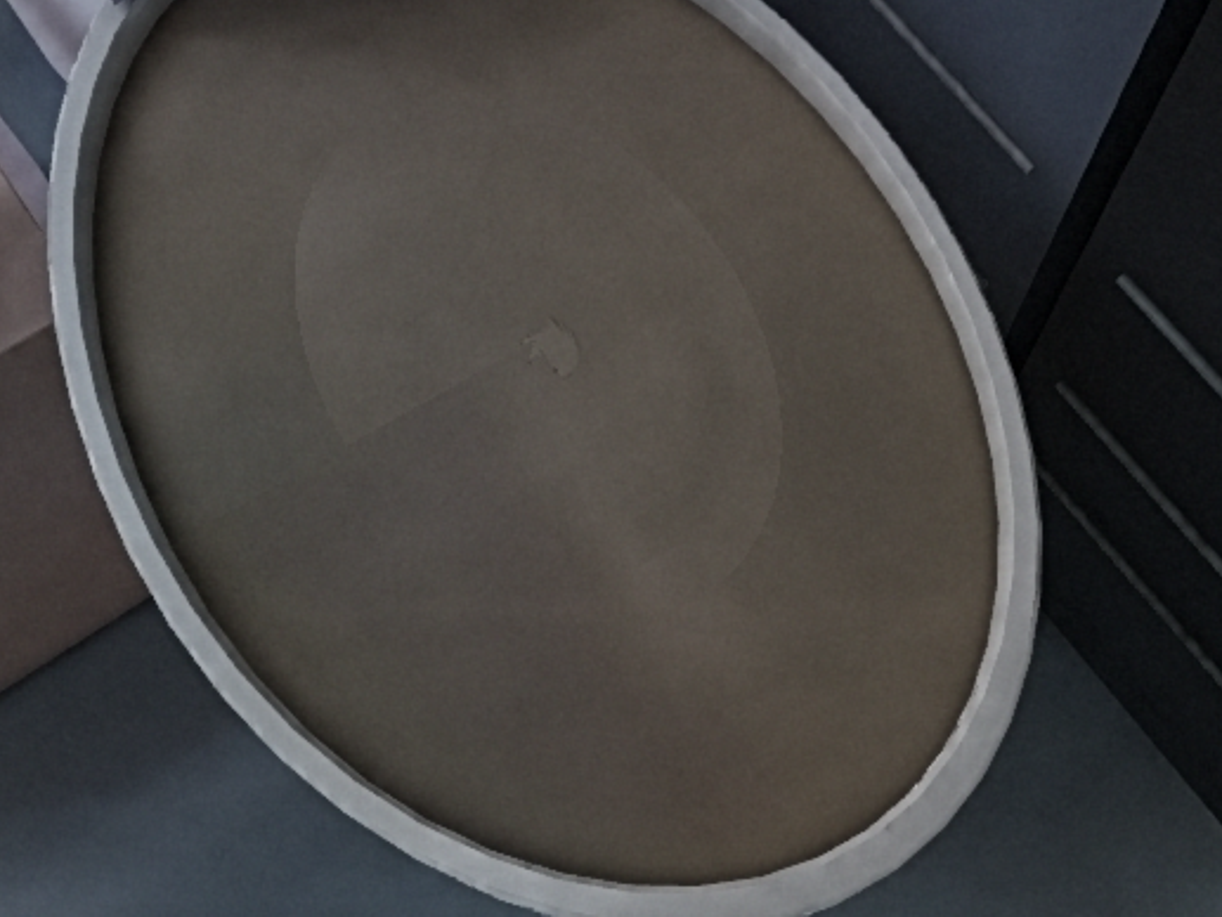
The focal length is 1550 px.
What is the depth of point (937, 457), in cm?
83.1
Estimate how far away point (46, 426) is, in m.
0.98
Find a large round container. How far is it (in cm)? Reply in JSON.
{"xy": [518, 509], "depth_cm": 80.2}
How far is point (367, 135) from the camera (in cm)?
87.4
